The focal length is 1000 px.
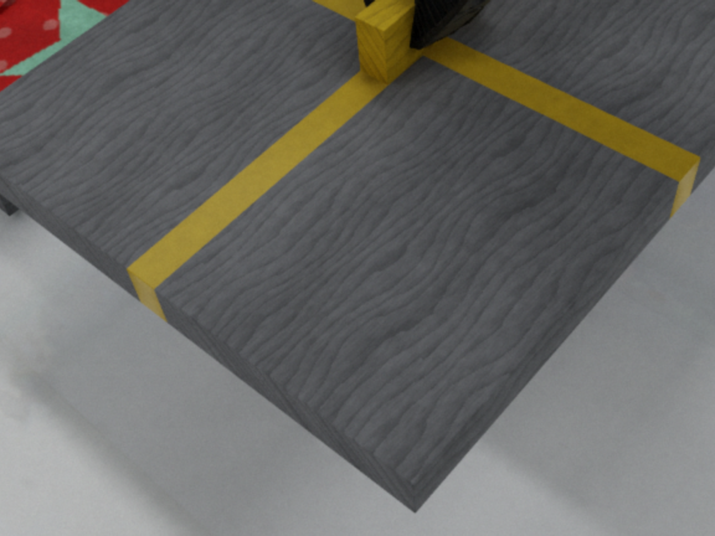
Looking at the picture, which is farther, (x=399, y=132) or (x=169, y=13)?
(x=169, y=13)

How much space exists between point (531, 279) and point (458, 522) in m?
0.104

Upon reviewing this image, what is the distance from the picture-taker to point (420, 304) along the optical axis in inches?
12.37

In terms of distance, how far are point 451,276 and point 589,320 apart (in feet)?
0.382

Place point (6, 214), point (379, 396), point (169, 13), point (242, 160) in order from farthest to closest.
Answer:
point (6, 214)
point (169, 13)
point (242, 160)
point (379, 396)

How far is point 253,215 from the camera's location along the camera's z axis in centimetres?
34.2

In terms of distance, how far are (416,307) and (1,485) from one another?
18.9 cm

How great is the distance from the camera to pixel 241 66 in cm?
39.0

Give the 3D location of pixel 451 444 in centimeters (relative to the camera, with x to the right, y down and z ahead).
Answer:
(2.7, 5.1, 28.7)

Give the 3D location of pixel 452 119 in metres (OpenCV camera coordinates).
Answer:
(0.034, -0.054, 0.362)

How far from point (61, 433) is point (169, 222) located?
0.375 ft

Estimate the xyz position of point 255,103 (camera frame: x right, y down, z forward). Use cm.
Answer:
(-3.9, -6.2, 37.6)

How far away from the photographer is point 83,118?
379 millimetres

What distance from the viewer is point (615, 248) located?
0.322 m

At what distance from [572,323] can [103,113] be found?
0.192 m

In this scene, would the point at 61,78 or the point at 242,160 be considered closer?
the point at 242,160

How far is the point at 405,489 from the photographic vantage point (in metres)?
0.285

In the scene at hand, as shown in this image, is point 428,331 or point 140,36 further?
point 140,36

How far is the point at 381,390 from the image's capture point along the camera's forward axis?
0.973 ft

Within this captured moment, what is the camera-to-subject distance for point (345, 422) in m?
0.291

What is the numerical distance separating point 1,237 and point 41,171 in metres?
0.117

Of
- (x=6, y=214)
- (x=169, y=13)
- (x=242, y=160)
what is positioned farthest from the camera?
(x=6, y=214)

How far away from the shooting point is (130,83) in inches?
15.30
